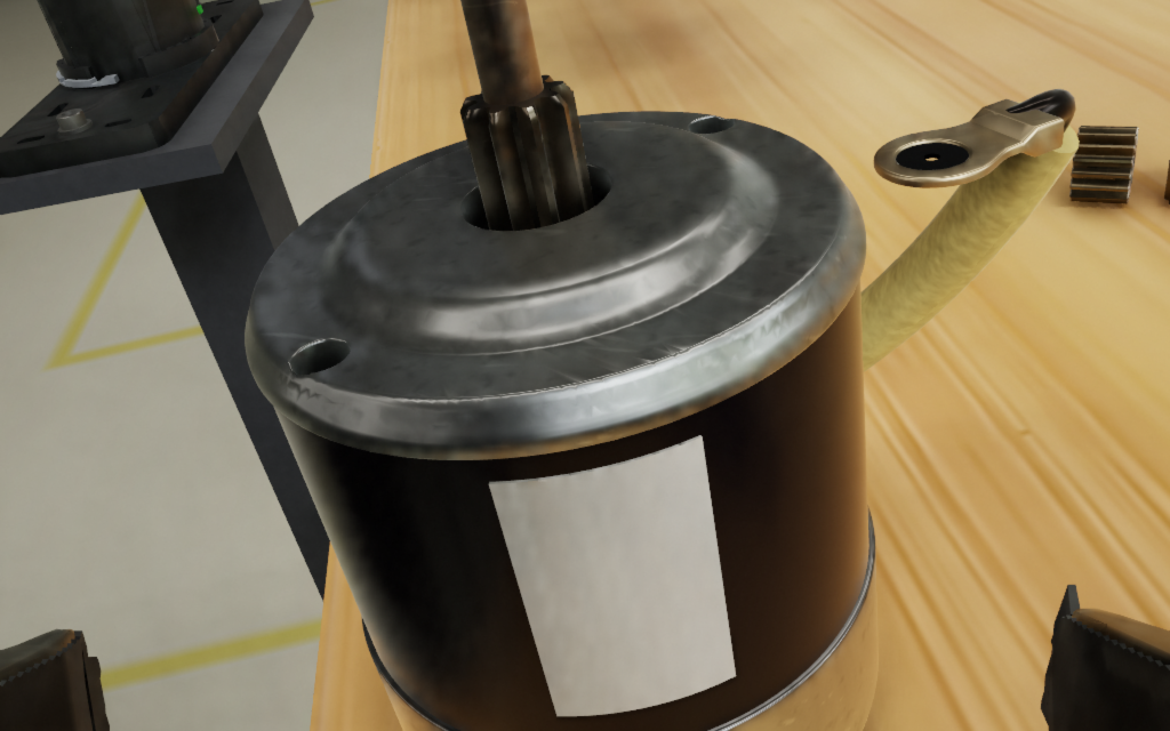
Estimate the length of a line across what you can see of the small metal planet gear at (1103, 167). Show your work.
Real span ≈ 1.9 cm
Edges: (1100, 203), (1107, 125)
Apparent span = √((1107 - 1100)² + (203 - 125)²) = 78 px
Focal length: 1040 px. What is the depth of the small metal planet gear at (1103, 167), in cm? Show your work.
Distance from the camera = focal length · real span / apparent span = 1040 · 1.9 / 78 = 25.3 cm
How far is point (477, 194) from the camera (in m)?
0.118
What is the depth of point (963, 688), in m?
0.151
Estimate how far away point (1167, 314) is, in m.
0.217
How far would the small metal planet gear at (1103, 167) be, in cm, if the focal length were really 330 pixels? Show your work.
Distance from the camera = focal length · real span / apparent span = 330 · 1.9 / 78 = 8.0 cm
